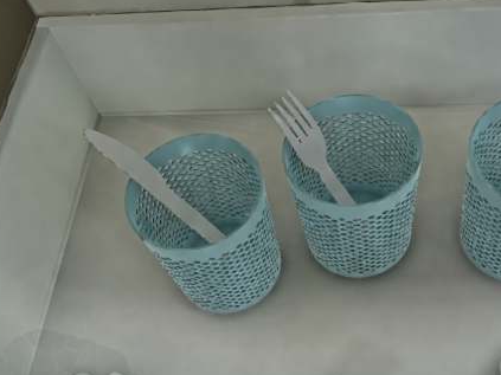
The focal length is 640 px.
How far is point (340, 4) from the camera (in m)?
0.489
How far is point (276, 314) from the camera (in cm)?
48.2
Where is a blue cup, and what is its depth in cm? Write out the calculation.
Position in the image: (328, 237)
Edge pixels: (352, 94), (352, 276)
Span in pixels = 276 - 94 = 182 px
Real span ~ 13.4 cm
Distance = focal length * real span / span in pixels = 640 * 13.4 / 182 = 47.1 cm
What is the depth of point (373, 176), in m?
0.508
